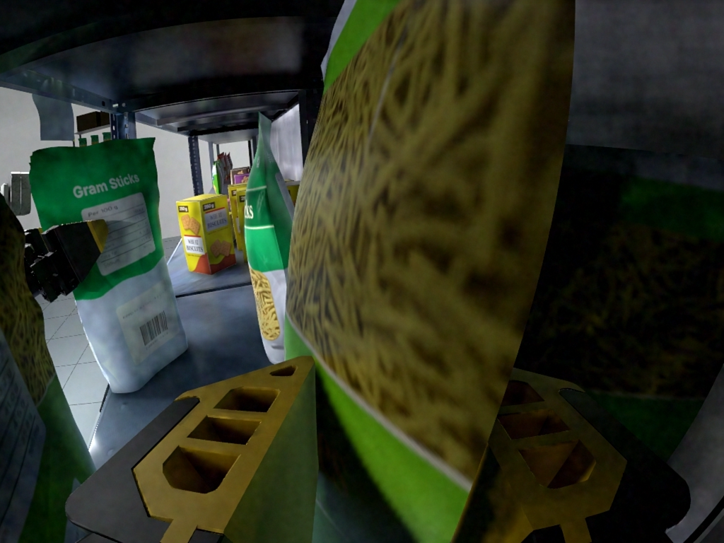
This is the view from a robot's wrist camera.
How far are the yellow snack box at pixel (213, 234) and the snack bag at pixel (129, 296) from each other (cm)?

About 40.5 centimeters.

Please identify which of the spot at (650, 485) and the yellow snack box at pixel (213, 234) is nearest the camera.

The spot at (650, 485).

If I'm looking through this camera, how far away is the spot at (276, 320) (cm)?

About 39.8 centimeters.

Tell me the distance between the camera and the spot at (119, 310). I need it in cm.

About 34.0 centimeters.

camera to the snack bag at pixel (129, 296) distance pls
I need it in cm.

About 35.3 centimeters.

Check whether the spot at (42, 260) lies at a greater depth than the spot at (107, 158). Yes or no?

No.

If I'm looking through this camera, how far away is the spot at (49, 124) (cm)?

About 26.5 centimeters.

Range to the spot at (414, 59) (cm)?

About 3.9 centimeters.

